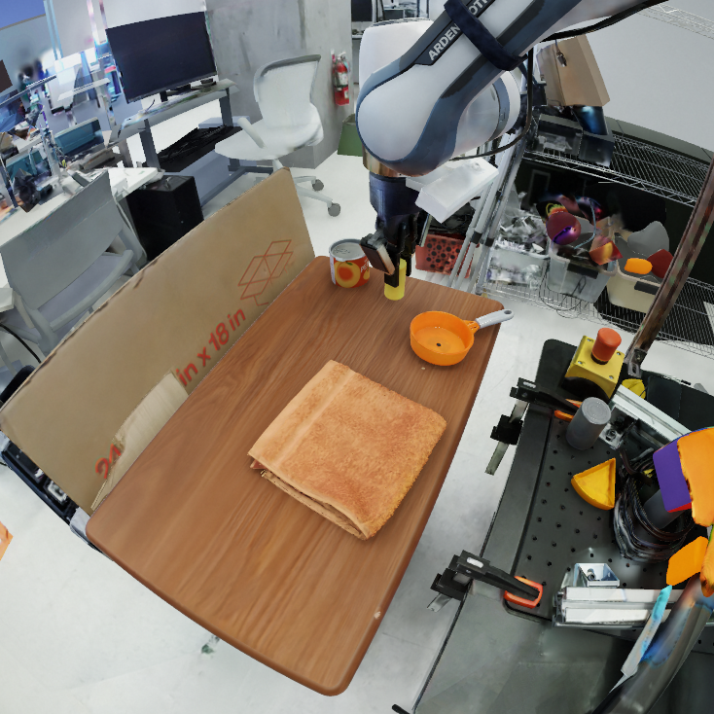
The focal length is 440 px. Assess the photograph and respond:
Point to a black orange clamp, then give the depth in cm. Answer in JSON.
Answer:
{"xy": [460, 581], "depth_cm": 44.8}

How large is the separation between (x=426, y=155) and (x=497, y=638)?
0.471 meters

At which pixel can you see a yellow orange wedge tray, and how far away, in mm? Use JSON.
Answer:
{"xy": [600, 491], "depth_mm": 473}

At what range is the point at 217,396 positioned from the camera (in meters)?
0.562

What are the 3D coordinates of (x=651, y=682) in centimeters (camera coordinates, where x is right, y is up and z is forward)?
(29.0, -32.4, 27.8)

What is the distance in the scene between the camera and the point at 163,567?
400 mm

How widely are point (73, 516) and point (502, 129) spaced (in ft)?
2.366

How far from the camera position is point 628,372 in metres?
0.616

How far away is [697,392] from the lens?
1.925 ft

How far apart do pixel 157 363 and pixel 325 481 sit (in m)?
0.278

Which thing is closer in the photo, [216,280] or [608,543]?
[608,543]

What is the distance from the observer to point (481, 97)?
321mm

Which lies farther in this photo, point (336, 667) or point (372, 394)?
point (372, 394)

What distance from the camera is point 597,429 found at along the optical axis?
0.484 m

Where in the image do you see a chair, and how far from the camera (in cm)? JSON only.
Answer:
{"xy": [50, 280], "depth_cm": 102.8}

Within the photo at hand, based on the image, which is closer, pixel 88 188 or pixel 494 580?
pixel 494 580

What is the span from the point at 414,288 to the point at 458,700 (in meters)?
0.588

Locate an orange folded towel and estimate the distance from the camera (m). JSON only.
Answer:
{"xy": [363, 450], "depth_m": 0.472}

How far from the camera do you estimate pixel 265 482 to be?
474 millimetres

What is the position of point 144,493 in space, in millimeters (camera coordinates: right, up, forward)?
(-252, -163, 461)

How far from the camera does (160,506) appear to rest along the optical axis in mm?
451
